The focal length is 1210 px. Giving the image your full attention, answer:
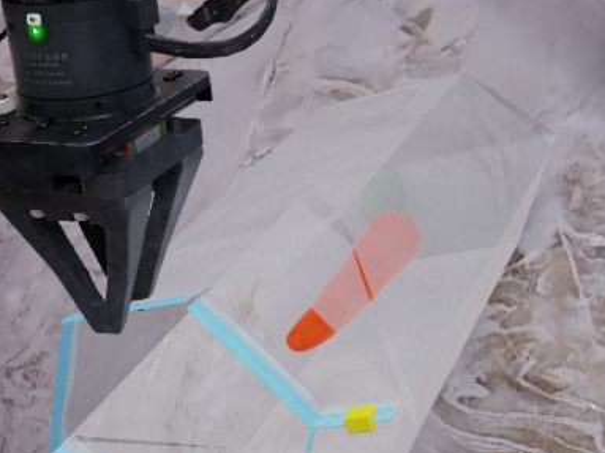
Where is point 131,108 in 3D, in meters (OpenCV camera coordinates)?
(-0.068, -0.047, 0.482)

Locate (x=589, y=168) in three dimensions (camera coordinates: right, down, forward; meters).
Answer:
(0.188, -0.038, 0.796)

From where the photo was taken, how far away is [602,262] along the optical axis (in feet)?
2.487

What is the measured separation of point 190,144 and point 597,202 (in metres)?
0.358

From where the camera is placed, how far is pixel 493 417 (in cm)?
74.4

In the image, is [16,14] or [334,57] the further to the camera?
[334,57]

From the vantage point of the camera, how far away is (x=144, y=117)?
48.0 cm

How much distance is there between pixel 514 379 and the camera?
0.750 m

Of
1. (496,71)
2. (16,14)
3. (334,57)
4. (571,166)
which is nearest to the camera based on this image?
(16,14)

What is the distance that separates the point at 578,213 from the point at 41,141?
0.429m

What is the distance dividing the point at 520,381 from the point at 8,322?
17.90 inches

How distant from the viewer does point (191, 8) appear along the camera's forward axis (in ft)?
3.604

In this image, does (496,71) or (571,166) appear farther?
(496,71)

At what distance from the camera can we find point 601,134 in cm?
80.4

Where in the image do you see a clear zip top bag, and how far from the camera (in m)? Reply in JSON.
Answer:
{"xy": [425, 172], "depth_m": 0.641}

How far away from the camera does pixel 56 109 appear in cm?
47.4

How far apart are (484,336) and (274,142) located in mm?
262

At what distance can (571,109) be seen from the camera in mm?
825
